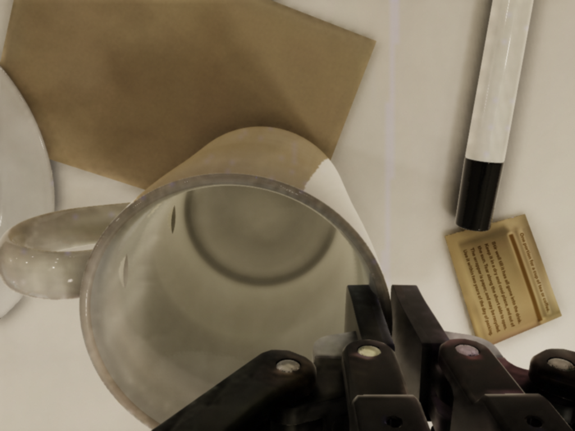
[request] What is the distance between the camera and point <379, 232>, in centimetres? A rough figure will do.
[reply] 30 centimeters
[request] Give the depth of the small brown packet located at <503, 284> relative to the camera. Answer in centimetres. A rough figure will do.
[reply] 30 centimeters
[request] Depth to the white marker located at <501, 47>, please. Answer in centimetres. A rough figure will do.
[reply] 26 centimeters
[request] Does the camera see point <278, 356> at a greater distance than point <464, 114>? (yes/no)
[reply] no
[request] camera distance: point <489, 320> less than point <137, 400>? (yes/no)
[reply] no
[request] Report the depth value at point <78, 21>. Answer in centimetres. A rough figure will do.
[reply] 26 centimeters
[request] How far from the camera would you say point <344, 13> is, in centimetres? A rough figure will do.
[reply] 27 centimeters
